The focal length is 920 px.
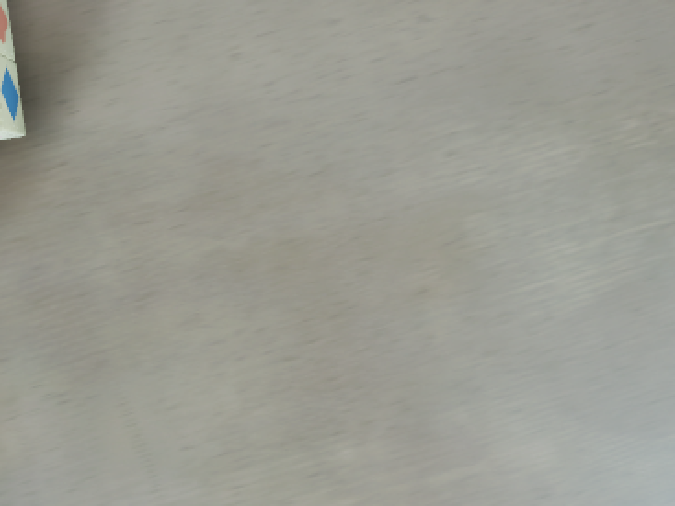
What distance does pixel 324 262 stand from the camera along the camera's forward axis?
225 mm

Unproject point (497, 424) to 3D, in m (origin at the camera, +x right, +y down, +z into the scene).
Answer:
(0.038, 0.040, 0.229)

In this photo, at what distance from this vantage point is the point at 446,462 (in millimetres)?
229

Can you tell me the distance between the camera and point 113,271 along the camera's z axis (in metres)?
0.223

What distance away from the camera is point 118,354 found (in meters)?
0.224

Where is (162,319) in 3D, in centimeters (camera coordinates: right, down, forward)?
(-4.2, 1.6, 22.4)

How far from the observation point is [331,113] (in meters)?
0.223

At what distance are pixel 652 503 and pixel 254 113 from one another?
133 millimetres

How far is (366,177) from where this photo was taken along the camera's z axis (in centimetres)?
22.5

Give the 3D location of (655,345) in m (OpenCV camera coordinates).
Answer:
(0.076, 0.021, 0.229)

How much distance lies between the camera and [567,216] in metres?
0.227

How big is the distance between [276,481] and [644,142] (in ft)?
0.397

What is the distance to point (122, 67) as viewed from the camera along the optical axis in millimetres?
221

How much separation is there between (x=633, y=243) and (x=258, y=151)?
9.4cm

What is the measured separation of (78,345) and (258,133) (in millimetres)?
67

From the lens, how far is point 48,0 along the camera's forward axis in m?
0.219

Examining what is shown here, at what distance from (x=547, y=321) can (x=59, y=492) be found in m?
0.124

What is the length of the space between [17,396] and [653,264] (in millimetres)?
157
